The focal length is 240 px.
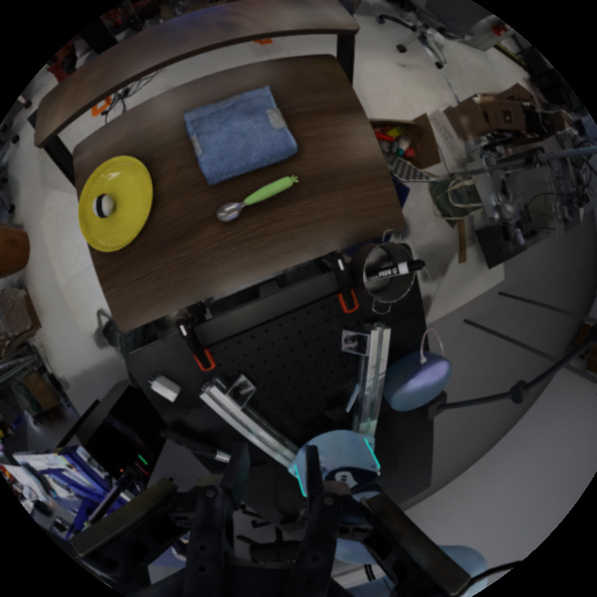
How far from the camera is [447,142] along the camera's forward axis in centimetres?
109.9

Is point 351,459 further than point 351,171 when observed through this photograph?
No

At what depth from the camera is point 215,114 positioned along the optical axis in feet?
1.047

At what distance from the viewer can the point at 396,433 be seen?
1.707 ft

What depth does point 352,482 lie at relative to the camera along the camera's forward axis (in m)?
0.278

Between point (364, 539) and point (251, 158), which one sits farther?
point (251, 158)

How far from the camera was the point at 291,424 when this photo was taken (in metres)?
0.440

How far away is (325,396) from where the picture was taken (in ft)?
1.433

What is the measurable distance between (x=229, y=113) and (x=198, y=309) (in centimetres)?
36.6

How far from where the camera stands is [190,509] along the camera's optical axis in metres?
0.065

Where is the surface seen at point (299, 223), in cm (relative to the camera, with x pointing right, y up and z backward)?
(0.2, 13.2, -40.6)

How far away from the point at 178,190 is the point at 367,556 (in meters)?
0.640

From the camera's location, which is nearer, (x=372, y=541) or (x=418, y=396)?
(x=372, y=541)

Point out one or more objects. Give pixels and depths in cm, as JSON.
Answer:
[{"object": "yellow plate", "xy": [134, 203], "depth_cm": 33.9}, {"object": "blue rounded case", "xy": [427, 375], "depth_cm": 36.6}, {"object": "white charger", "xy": [165, 389], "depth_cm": 36.5}, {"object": "blue towel", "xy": [230, 137], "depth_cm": 33.1}, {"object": "green handled spoon", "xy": [275, 187], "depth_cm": 36.6}]

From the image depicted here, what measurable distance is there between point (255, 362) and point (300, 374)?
85mm

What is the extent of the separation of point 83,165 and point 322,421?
75.6 cm

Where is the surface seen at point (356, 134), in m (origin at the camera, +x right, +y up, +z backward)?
(0.115, 0.324, -0.384)

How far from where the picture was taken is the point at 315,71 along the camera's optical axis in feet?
1.107
